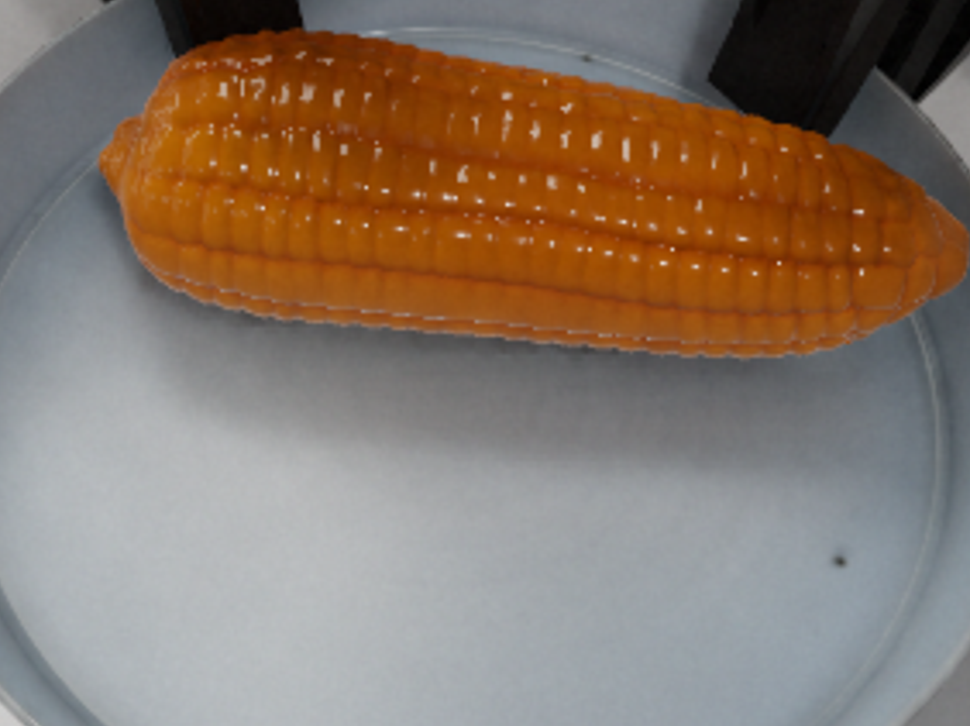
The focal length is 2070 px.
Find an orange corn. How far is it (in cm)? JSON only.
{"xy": [507, 221], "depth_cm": 30.8}
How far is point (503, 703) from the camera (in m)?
0.301
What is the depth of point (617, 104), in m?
0.316
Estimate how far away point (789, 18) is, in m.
0.336
